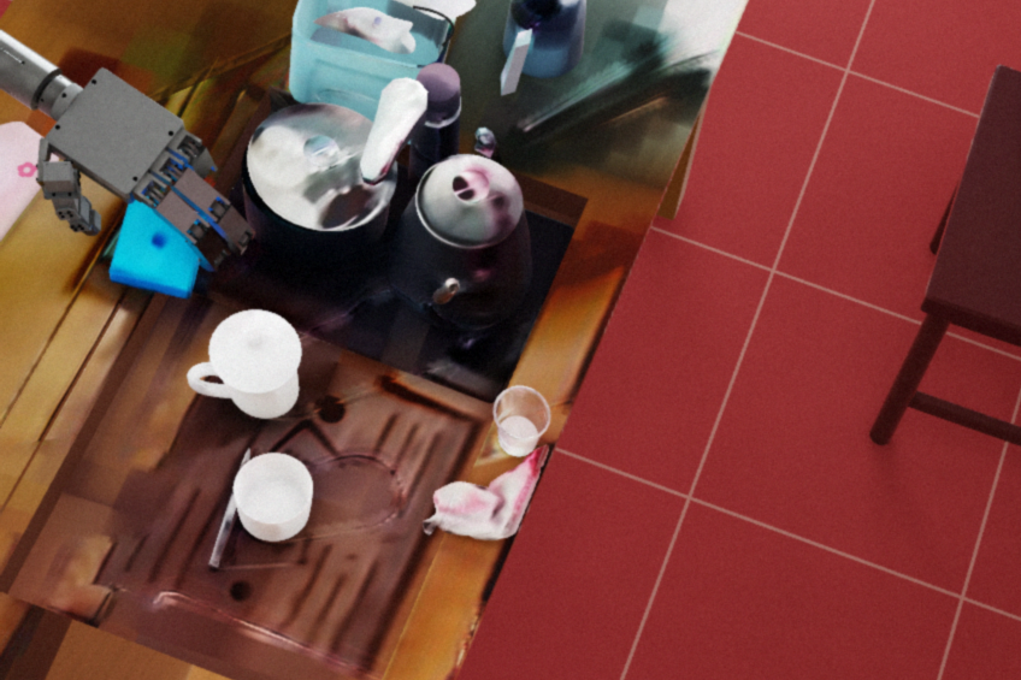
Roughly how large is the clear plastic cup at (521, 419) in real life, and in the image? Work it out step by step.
Real size ≈ 7.3 cm
Edge pixels: (521, 386), (521, 456)
Size in pixels = 456 − 386 = 70 px
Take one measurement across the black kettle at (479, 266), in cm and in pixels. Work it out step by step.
Real size ≈ 15.3 cm
Edge pixels: (388, 255), (532, 273)
Size in pixels = √((532 − 388)² + (273 − 255)²) = 145 px
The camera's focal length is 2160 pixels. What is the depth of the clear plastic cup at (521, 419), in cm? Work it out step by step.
Distance from the camera = focal length × real size ÷ size in pixels = 2160 × 7.3 ÷ 70 = 225.3 cm
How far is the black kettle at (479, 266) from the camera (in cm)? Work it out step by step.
Distance from the camera = focal length × real size ÷ size in pixels = 2160 × 15.3 ÷ 145 = 227.9 cm
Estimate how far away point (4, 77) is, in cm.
214.7
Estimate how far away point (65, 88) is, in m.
2.149
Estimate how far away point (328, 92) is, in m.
2.358
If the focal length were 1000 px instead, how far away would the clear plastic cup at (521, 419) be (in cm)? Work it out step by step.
Distance from the camera = focal length × real size ÷ size in pixels = 1000 × 7.3 ÷ 70 = 104.3 cm
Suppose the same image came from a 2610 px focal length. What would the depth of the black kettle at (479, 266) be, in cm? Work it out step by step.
Distance from the camera = focal length × real size ÷ size in pixels = 2610 × 15.3 ÷ 145 = 275.4 cm
